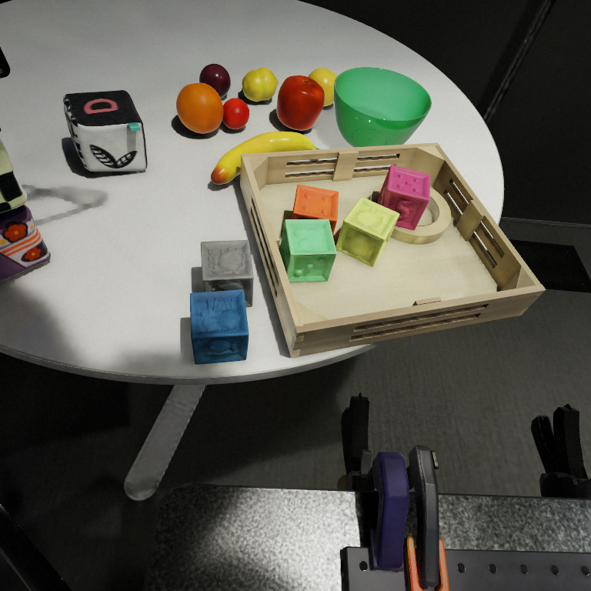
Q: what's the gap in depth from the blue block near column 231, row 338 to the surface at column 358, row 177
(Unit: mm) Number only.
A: 230
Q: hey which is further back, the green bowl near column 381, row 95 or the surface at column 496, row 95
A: surface at column 496, row 95
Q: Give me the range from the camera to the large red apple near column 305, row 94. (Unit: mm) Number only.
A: 644
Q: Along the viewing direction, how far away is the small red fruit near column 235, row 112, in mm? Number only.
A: 652
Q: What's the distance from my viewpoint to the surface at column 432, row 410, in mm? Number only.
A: 1239
